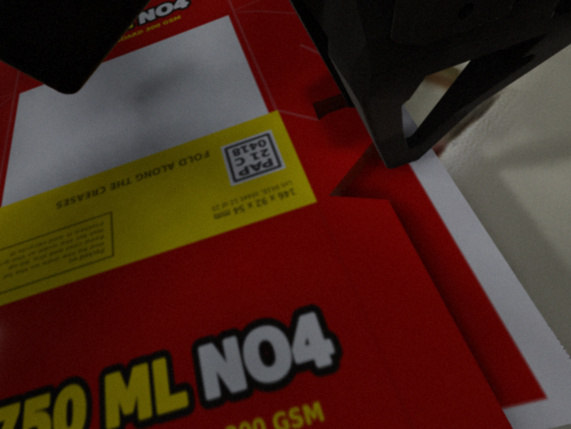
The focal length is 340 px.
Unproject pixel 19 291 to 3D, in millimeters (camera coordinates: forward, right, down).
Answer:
(137, -116, 34)

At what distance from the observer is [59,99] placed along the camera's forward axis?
0.196 meters

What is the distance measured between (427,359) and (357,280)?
0.031 meters

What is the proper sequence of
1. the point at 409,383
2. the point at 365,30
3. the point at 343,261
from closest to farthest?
the point at 365,30, the point at 409,383, the point at 343,261

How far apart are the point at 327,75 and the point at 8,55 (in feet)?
0.455

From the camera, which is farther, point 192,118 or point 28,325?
point 192,118

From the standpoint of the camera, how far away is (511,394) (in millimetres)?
114

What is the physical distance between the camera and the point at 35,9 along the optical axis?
0.062 m

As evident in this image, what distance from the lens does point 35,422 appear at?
4.39 inches

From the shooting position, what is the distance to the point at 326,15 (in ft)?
0.295

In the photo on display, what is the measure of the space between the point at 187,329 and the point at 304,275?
4.7 centimetres

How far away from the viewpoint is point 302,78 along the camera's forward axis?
17.6 centimetres

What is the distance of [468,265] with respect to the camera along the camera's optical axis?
134mm

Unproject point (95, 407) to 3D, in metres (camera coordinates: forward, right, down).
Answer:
(0.112, -0.066, 0.067)

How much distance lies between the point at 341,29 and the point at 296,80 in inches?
3.72

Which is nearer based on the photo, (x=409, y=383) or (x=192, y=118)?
(x=409, y=383)

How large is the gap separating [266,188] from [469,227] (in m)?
0.080

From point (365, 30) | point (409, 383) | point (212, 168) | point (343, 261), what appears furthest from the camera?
point (212, 168)

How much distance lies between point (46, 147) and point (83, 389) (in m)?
0.133

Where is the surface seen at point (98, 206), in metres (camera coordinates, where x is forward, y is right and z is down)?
(0.153, -0.089, -0.004)

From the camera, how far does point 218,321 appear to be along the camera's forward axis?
12.2cm

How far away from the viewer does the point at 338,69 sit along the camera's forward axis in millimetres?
92

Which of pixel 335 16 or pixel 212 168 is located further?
pixel 212 168
